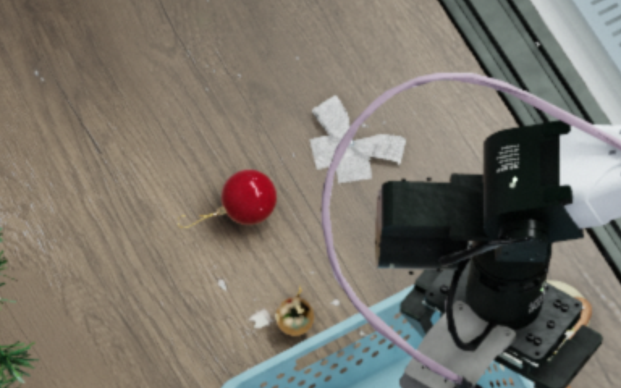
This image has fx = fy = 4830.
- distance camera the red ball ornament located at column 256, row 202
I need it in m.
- 3.8 m
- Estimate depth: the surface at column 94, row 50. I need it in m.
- 3.9 m
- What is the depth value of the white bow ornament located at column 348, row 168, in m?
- 3.8 m
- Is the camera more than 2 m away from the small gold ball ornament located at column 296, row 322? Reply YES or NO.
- YES
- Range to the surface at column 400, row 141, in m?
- 3.8 m
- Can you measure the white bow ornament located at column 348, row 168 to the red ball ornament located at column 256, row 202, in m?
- 0.1 m
